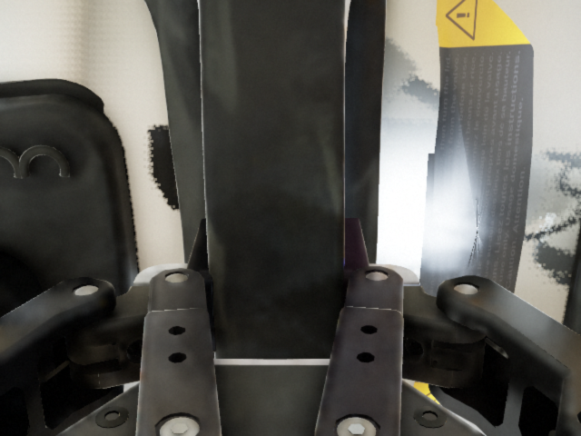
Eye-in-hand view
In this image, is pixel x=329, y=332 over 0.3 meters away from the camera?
No
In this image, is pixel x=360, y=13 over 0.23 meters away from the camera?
No
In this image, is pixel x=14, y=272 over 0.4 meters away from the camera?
No
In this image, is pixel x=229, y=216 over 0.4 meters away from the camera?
No
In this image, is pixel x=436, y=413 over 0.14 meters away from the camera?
No
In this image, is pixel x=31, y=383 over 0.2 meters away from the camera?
No
